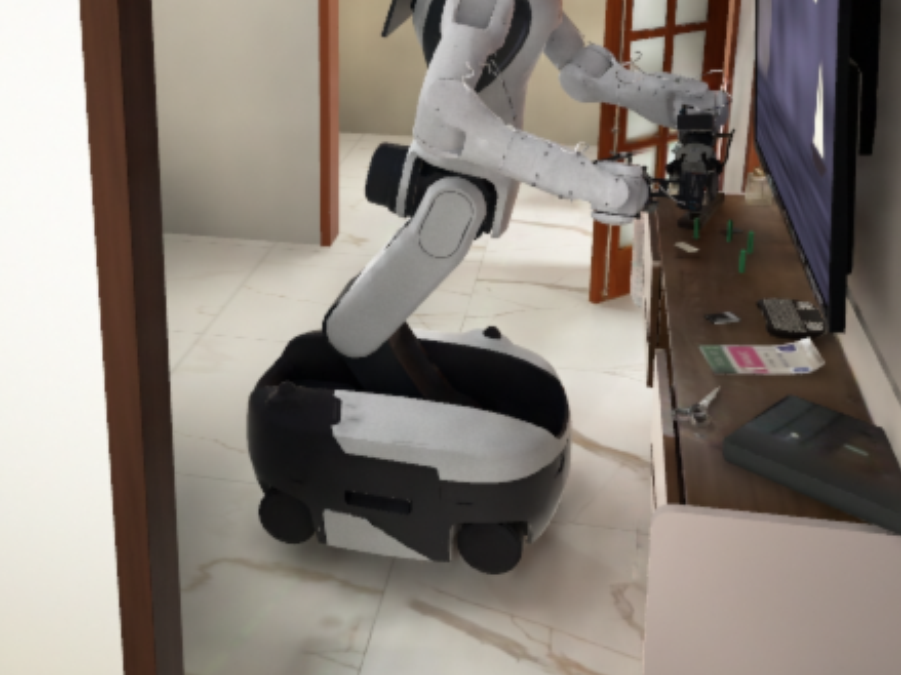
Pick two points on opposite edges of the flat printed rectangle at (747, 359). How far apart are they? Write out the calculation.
True size ≈ 17.1 cm
Endpoints: (708, 362), (820, 355)
Apparent size = √((820 − 708)² + (362 − 355)²) = 112 px
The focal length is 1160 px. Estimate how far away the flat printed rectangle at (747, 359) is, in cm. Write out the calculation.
Depth = focal length × true size / apparent size = 1160 × 17.1 / 112 = 177.1 cm
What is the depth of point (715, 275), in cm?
220.4
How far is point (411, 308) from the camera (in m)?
2.587
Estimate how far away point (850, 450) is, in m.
1.515
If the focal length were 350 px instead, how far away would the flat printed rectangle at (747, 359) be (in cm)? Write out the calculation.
Depth = focal length × true size / apparent size = 350 × 17.1 / 112 = 53.4 cm
